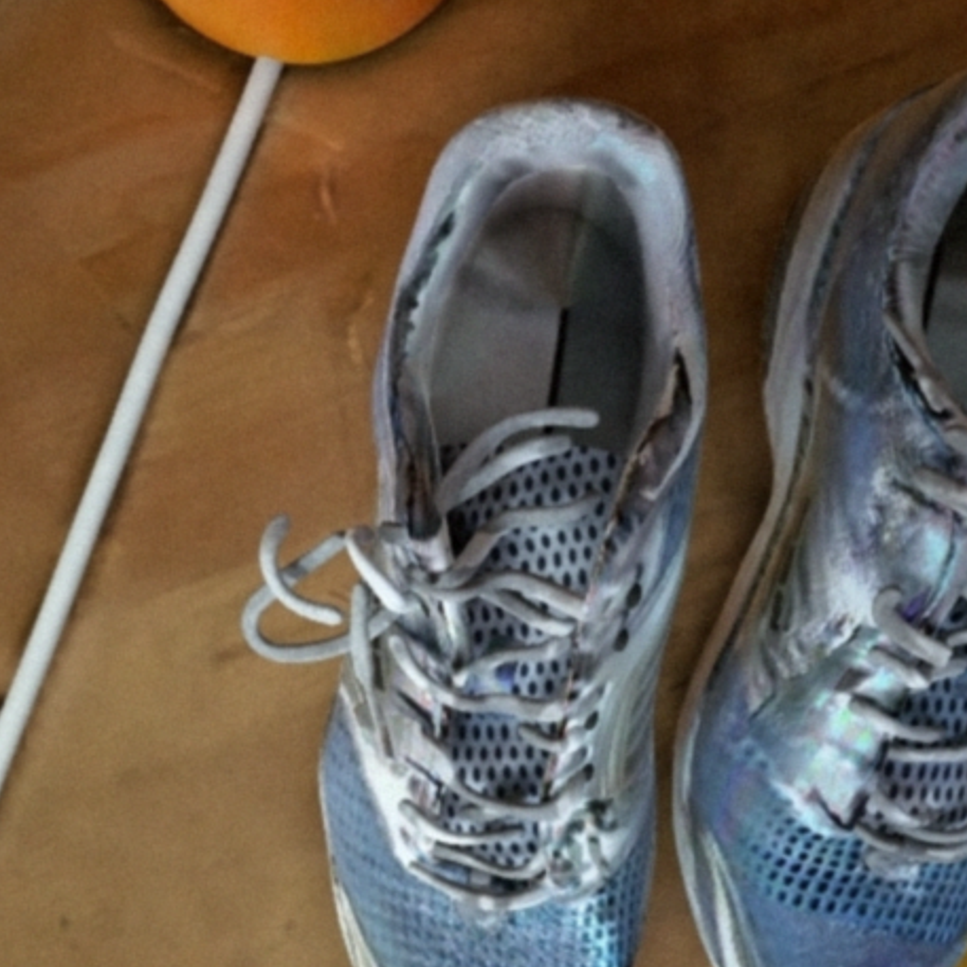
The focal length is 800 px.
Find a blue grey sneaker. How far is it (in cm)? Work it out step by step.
Pixel: (589, 466)
Endpoints: (262, 571), (672, 619)
Size in pixels = sqrt((672 - 262)**2 + (619 - 571)**2) = 413 px
Real size ~ 8.5 cm
Distance = focal length * real size / size in pixels = 800 * 8.5 / 413 = 16.5 cm
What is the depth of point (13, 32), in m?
0.260
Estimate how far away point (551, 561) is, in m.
0.171
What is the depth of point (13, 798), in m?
0.257
